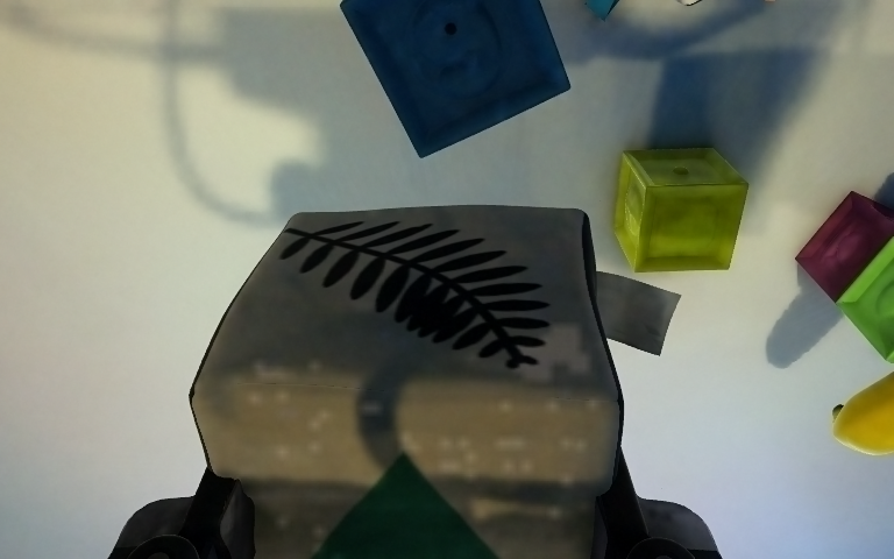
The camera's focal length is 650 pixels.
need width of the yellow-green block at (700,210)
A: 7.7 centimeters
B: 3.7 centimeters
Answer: A
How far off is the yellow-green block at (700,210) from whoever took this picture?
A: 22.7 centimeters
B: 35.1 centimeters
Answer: B
